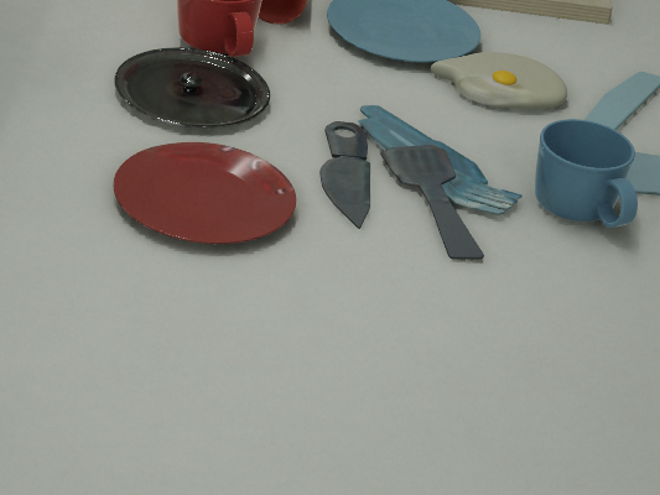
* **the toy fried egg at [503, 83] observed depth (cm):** 130
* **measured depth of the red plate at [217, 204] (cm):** 115
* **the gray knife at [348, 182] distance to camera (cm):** 119
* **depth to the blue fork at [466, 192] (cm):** 120
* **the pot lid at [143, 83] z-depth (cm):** 126
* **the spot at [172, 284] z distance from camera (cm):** 109
